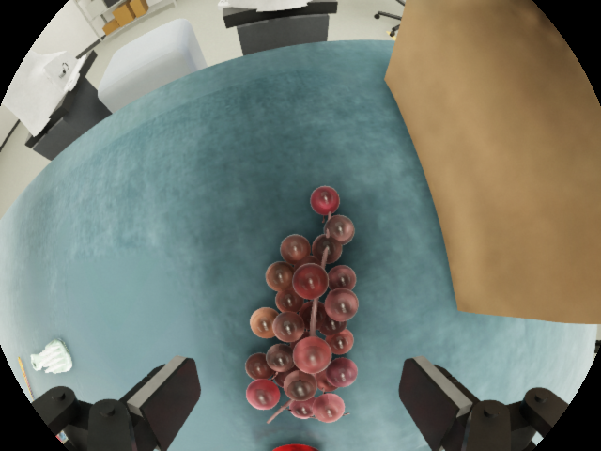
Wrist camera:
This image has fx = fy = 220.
point [521, 196]/point [475, 178] farther from lens: Point [475, 178]
the grapes at [294, 284] distance to camera: 115 millimeters
point [514, 273] depth: 82 millimeters
point [482, 245] z distance from camera: 112 millimeters
measured depth of point [470, 70]: 81 millimeters
point [462, 122] observed depth: 105 millimeters
